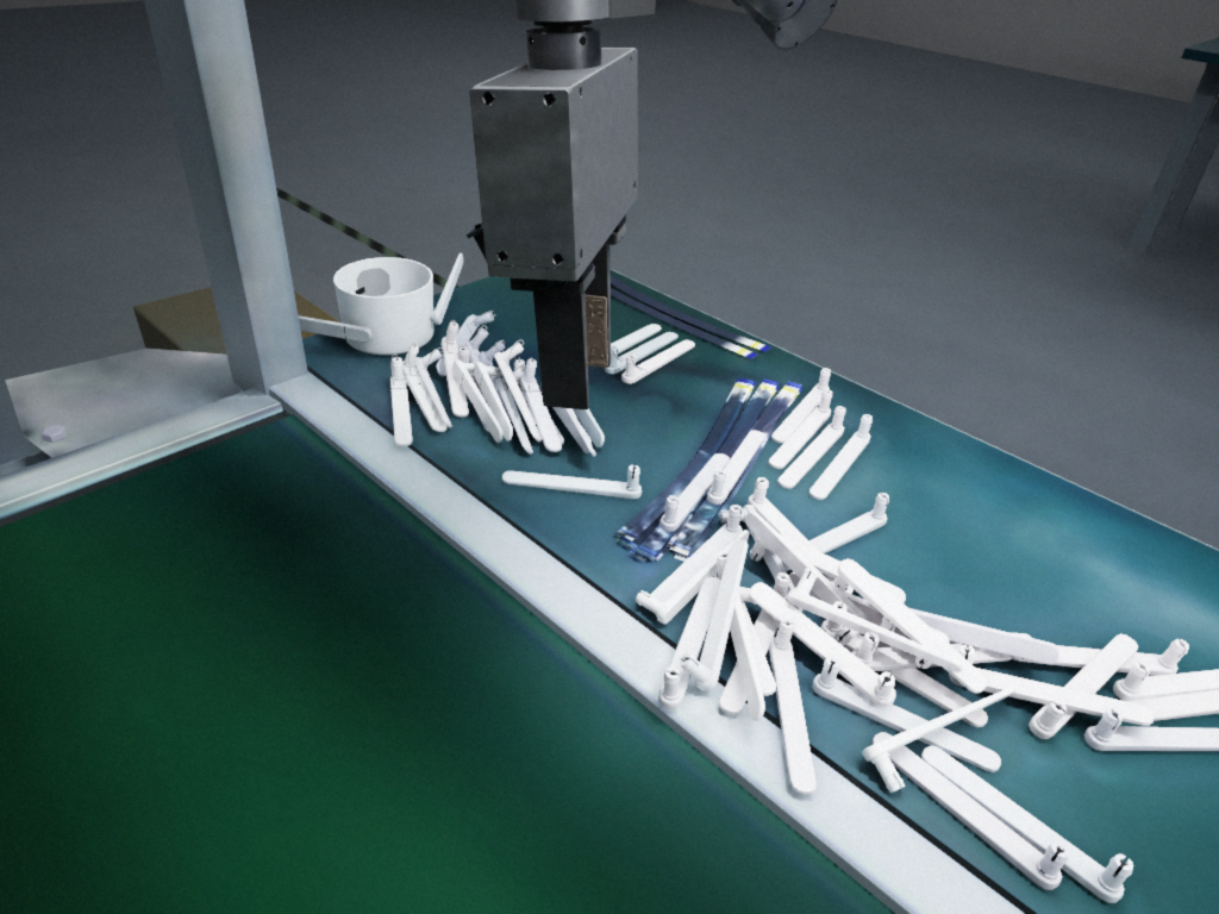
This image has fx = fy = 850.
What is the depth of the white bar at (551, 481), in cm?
63.1
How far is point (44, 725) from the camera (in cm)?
45.5
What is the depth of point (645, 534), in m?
0.594
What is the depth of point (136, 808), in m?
0.420
